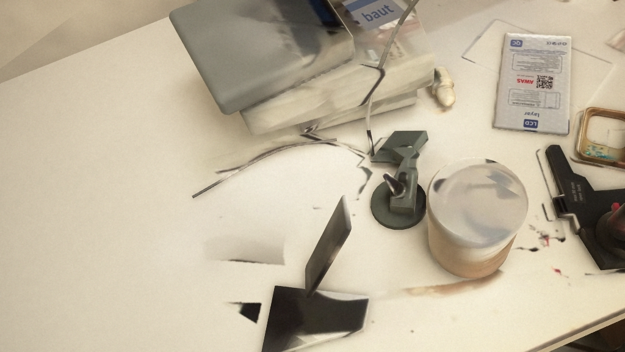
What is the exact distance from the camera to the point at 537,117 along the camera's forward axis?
2.114 ft

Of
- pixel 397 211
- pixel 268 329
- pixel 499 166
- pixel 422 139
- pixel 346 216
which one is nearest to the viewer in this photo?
pixel 346 216

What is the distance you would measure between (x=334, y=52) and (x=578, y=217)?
328 mm

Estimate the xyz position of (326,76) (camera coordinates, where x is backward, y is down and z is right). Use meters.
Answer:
(-0.600, -0.117, 0.017)

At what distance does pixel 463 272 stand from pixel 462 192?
102 millimetres

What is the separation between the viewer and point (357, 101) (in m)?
0.622

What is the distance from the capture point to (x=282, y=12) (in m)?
0.620

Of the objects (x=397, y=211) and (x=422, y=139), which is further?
(x=422, y=139)

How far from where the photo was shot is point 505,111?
0.658 m

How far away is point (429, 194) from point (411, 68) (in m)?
0.173

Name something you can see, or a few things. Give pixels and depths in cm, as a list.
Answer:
- black flat panel (290, 323): 56.0 cm
- white rectangular package (548, 84): 66.8 cm
- grey-lidded box (285, 49): 58.6 cm
- black clamp (598, 229): 53.4 cm
- phone case (604, 151): 60.7 cm

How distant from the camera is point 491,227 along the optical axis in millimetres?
471

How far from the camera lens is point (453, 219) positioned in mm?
481

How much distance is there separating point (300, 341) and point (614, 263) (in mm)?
338

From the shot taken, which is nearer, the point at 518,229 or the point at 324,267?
the point at 518,229

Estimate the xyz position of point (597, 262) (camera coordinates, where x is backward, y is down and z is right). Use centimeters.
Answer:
(-54.0, 9.2, 30.3)

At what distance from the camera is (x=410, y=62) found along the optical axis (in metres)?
0.590

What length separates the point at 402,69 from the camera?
0.594 metres
